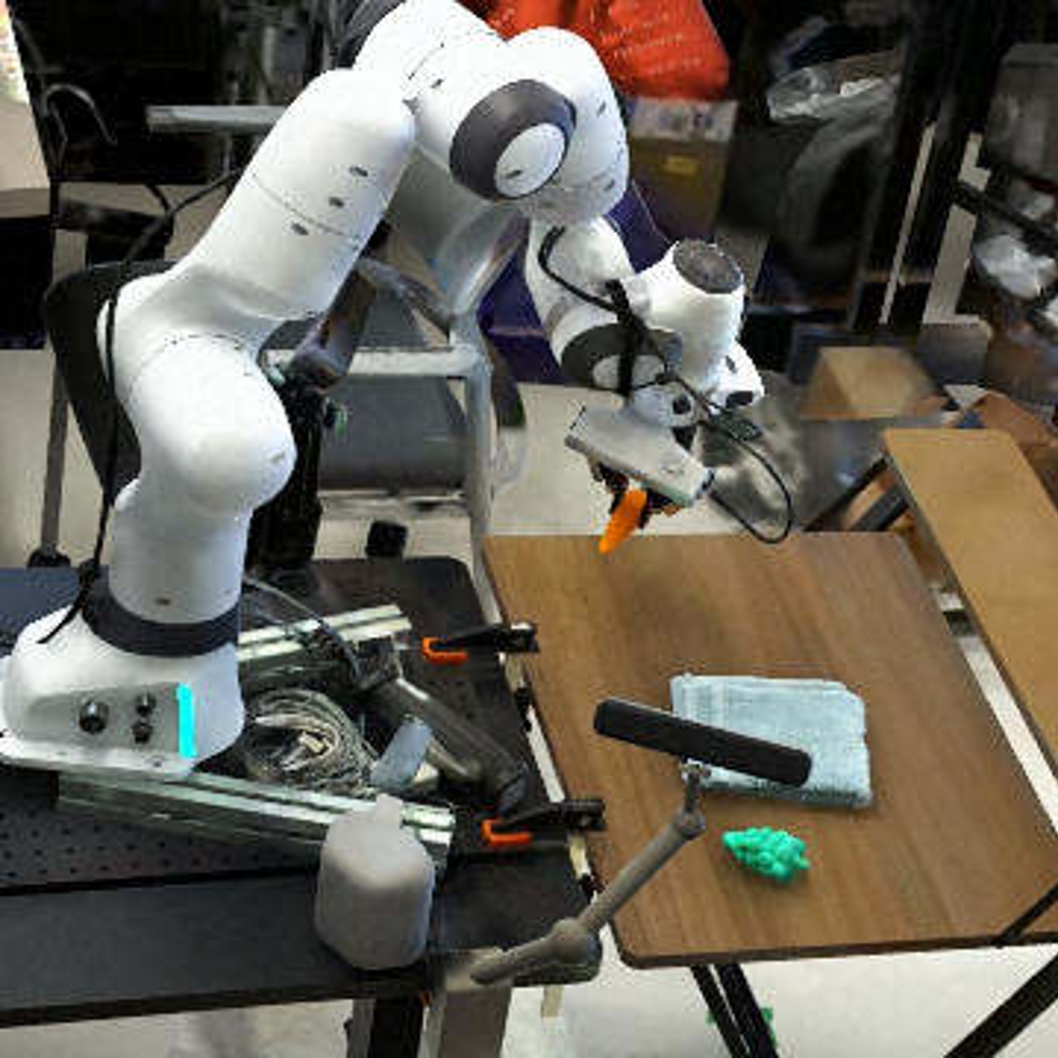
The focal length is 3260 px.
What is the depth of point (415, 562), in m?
3.201
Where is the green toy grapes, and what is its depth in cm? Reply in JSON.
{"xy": [777, 853], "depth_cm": 289.2}
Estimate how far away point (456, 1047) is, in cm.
268.5
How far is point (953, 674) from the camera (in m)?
3.243
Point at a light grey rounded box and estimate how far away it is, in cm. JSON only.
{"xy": [371, 924], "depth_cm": 266.8}
